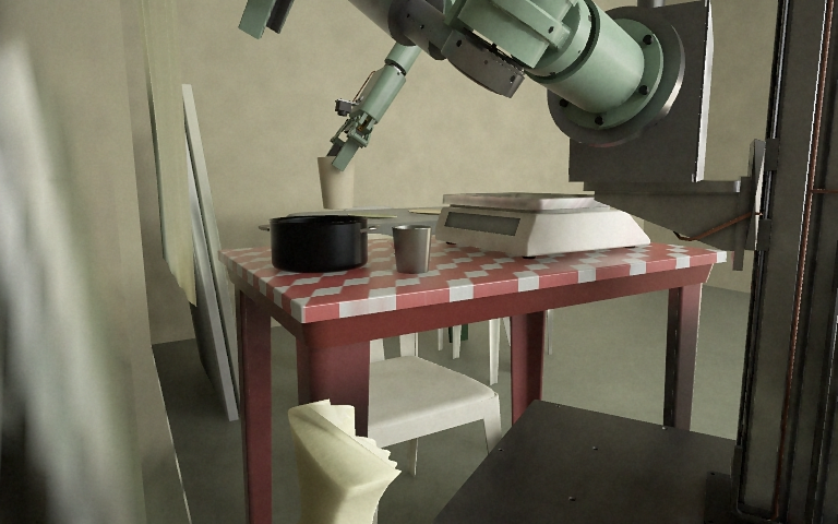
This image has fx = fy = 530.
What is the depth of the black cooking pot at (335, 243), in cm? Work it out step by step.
Actual span: about 16.5 cm
Edges: (270, 244), (367, 244)
Apparent span = 367 - 270 = 97 px
Depth = focal length * actual span / apparent span = 530 * 16.5 / 97 = 90.2 cm
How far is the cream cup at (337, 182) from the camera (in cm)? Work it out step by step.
Actual span: about 5.8 cm
Edges: (319, 182), (353, 182)
Apparent span = 353 - 319 = 34 px
Depth = focal length * actual span / apparent span = 530 * 5.8 / 34 = 90.4 cm
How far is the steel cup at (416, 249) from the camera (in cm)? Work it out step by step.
Actual span: about 6.1 cm
Edges: (394, 249), (431, 249)
Apparent span = 431 - 394 = 37 px
Depth = focal length * actual span / apparent span = 530 * 6.1 / 37 = 87.4 cm
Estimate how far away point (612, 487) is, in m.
0.910
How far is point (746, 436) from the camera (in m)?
0.759
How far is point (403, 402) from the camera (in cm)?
118.5
